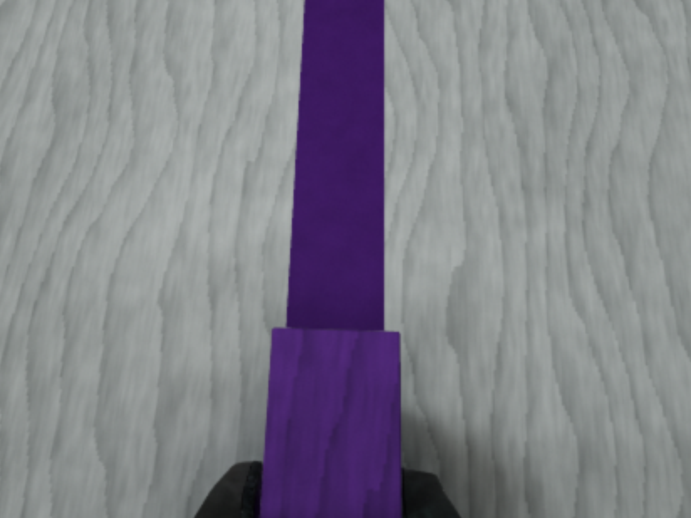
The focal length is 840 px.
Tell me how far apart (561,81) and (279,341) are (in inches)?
2.98

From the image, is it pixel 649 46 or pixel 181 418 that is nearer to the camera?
pixel 181 418

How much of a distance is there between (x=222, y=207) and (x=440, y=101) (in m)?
0.040

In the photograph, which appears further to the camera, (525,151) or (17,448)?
(525,151)

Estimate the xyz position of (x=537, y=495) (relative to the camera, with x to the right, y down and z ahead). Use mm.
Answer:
(25, 31, 110)

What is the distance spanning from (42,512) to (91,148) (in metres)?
0.056

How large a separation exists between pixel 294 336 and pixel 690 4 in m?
0.102

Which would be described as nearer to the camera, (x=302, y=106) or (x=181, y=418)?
(x=181, y=418)

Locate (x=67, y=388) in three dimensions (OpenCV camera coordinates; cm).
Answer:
(-3.8, 1.8, 11.4)

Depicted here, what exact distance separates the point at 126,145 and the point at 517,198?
6.2cm

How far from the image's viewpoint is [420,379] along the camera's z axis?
4.57 inches

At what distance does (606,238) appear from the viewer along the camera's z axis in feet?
0.416

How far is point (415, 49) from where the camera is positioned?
142 millimetres

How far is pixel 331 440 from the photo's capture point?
8.6 centimetres

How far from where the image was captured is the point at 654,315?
12.1 centimetres

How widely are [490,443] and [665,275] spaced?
0.121ft

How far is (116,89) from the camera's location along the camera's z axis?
0.137 meters

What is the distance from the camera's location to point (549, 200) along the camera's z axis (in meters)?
0.129

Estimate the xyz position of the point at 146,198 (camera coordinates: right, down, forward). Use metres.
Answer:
(-0.031, -0.009, 0.128)

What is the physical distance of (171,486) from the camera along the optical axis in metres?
0.109

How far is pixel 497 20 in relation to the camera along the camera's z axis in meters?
0.145
